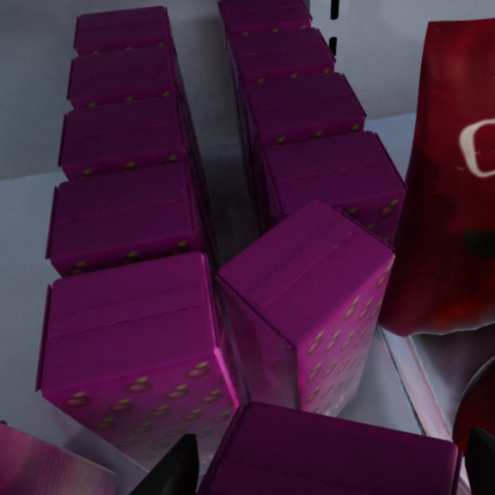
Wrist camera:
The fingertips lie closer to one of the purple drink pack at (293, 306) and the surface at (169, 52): the purple drink pack at (293, 306).
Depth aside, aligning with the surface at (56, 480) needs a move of 94 millimetres left and 32 millimetres down.
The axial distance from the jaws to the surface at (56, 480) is 15 millimetres.
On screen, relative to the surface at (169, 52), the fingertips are lower.
